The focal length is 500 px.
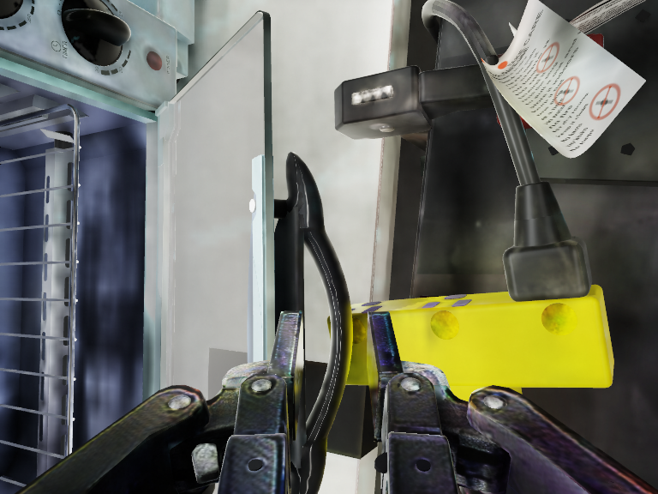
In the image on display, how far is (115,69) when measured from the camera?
0.28 metres

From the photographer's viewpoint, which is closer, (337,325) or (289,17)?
(337,325)

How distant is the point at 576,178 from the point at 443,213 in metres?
0.06

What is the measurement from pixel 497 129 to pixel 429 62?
91.8 centimetres

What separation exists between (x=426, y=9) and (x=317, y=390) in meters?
0.21

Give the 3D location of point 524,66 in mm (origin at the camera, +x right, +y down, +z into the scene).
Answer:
(60, -56, 154)

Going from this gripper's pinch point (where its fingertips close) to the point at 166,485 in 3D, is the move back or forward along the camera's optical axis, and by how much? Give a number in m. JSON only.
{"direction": "back", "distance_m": 0.058}

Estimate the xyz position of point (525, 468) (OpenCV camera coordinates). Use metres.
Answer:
(0.040, 0.045, 0.102)

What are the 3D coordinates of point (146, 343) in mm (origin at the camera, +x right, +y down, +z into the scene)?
(-111, 59, 305)

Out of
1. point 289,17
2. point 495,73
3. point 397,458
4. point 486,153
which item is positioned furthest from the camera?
point 289,17

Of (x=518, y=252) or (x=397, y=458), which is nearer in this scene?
(x=397, y=458)

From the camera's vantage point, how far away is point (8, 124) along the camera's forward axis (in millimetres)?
297

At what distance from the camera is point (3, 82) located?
9.87 inches

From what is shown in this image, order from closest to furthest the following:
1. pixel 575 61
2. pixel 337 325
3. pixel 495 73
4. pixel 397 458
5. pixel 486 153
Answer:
pixel 397 458, pixel 575 61, pixel 495 73, pixel 337 325, pixel 486 153

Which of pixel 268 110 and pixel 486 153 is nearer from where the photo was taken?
pixel 268 110

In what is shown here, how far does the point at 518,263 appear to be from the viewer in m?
0.17

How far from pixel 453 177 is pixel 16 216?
330 mm

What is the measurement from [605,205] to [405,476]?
6.43 inches

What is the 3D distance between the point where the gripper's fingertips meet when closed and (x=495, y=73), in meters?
0.10

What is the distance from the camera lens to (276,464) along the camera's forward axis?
91 mm

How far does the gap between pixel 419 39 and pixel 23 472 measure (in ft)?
3.39

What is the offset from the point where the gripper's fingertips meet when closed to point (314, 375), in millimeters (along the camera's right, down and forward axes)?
(-10, 44, 126)

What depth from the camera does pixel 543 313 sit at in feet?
0.56

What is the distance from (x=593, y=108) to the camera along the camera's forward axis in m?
0.11

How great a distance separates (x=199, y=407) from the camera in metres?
0.11

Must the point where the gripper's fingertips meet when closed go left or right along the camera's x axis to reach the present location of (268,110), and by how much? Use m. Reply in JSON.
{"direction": "left", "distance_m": 0.024}

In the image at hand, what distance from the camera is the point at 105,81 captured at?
27.0 centimetres
